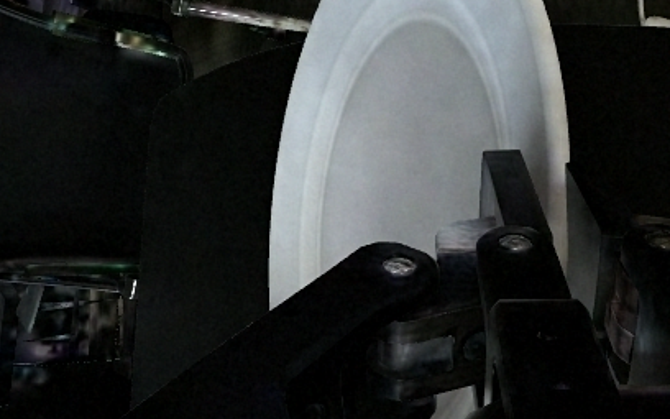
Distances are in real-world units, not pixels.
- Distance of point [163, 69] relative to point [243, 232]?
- 958 millimetres
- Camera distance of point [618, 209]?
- 140 millimetres
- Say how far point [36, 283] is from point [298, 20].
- 597 millimetres
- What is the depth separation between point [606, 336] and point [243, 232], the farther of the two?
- 227 millimetres
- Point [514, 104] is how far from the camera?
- 177 millimetres
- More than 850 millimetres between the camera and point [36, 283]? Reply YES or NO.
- YES
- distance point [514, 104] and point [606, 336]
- 58 millimetres
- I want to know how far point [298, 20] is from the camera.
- 1298 millimetres
